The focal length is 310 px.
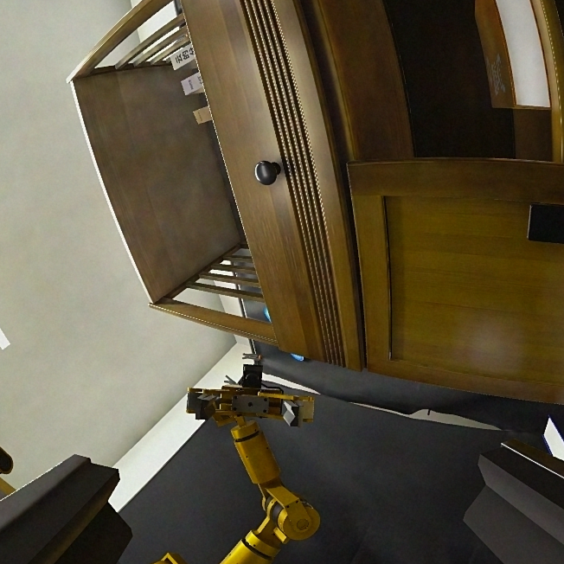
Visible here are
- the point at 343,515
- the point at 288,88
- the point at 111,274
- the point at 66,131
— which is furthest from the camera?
the point at 111,274

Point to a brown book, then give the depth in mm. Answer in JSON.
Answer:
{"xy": [522, 58], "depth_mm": 163}

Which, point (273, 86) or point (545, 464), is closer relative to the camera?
point (545, 464)

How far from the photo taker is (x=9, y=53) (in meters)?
0.827

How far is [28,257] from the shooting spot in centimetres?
119.3

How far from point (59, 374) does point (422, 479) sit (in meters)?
1.758

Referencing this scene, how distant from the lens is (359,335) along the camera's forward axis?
378 millimetres

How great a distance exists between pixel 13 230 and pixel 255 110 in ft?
4.967

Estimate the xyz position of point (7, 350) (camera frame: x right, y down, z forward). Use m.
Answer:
(-1.370, 0.362, 1.113)

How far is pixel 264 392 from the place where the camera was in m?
0.396

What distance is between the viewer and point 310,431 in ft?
3.227

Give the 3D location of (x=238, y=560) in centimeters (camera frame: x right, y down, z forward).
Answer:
(-7.7, 54.0, 43.3)

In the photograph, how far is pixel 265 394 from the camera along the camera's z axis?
38.7 cm

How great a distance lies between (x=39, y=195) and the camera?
1.193 meters

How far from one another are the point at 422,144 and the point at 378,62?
226 millimetres

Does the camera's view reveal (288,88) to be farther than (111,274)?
No

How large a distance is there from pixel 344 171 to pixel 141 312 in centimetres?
182.1

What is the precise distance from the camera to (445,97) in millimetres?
445
